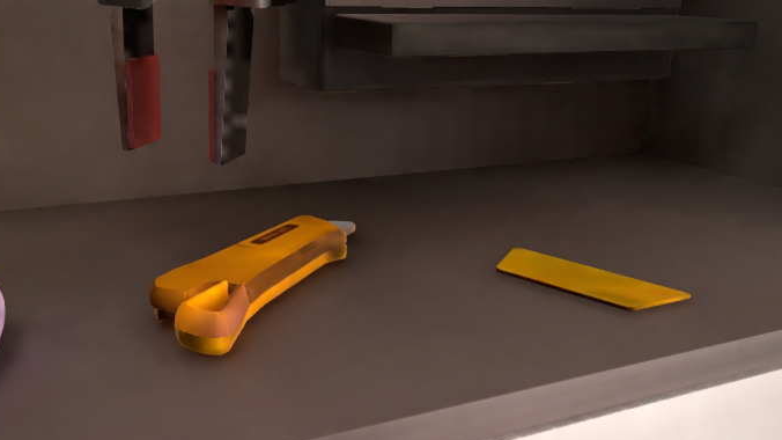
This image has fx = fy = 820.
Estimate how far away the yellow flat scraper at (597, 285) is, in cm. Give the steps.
Physical size: about 8.9 cm
Edges: (502, 259), (663, 303)
Size in pixels = sqrt((663 - 502)^2 + (303 - 259)^2) = 167 px
Depth = focal length * physical size / size in pixels = 820 * 8.9 / 167 = 43.7 cm
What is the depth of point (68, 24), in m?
0.524
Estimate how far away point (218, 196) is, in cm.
58.7
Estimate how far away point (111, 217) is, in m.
0.531
